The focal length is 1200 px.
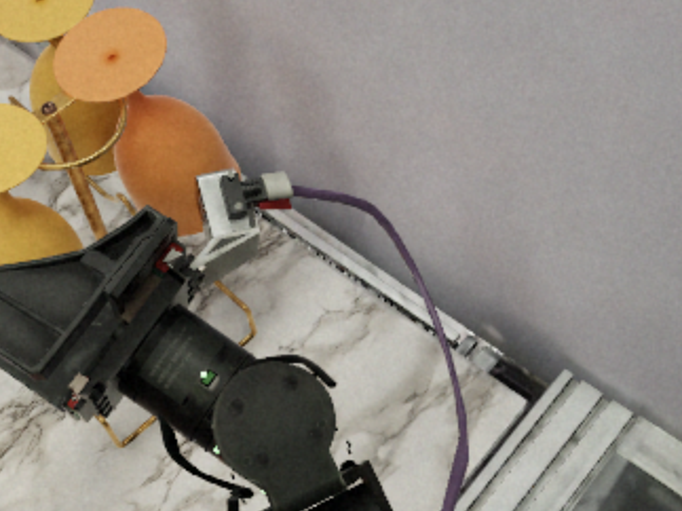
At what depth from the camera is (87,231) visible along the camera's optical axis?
1126 mm

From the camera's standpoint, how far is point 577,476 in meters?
0.965

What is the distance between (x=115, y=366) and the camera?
61.2 cm

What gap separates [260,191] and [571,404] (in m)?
0.441

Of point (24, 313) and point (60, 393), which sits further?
point (60, 393)

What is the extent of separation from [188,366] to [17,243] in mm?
225

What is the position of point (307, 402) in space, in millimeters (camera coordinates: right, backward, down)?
(-16, -556, 68)

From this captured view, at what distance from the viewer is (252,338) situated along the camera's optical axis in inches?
41.37

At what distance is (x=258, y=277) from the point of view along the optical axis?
1084mm

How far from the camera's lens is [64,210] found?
3.741ft

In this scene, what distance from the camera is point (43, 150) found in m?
0.745

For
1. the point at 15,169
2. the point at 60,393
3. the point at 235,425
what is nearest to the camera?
the point at 235,425

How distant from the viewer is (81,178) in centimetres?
83.0

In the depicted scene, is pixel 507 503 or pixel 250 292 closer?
pixel 507 503

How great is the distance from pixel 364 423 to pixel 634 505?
0.231 m

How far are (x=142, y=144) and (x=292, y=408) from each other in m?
0.339

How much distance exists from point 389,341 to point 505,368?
4.08 inches

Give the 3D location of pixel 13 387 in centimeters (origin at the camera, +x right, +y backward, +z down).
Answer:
(-28.4, -105.1, 11.5)

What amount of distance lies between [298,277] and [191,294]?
394 millimetres

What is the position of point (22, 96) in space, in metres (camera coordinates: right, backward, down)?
(-0.318, -1.214, -0.159)

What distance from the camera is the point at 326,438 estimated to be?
553mm

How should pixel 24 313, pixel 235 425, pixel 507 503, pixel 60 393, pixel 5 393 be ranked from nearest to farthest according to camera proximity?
pixel 235 425 < pixel 24 313 < pixel 60 393 < pixel 507 503 < pixel 5 393
